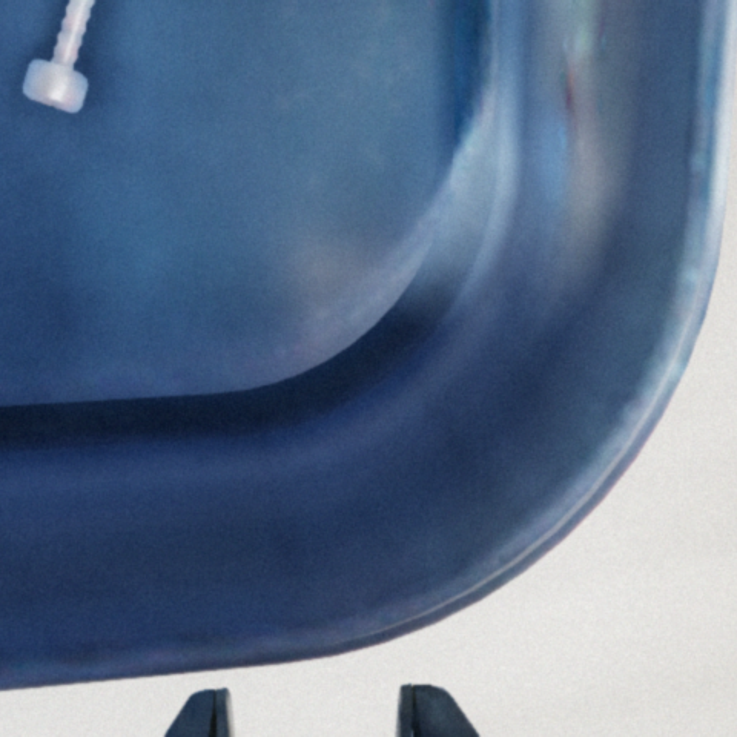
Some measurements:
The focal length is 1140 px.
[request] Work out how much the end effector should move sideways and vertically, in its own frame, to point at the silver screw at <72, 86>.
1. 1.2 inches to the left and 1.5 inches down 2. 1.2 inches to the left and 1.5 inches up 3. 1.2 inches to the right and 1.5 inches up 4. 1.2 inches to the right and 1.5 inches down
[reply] 2
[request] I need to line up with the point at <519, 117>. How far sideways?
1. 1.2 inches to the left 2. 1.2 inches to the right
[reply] 2
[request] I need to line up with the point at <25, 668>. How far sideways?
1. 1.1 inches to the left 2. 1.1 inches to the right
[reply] 1
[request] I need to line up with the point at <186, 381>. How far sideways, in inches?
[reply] 0.7 inches to the left.
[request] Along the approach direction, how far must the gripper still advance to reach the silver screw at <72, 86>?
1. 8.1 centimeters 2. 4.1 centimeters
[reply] 1
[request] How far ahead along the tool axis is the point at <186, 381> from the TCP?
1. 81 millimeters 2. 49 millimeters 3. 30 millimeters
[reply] 1
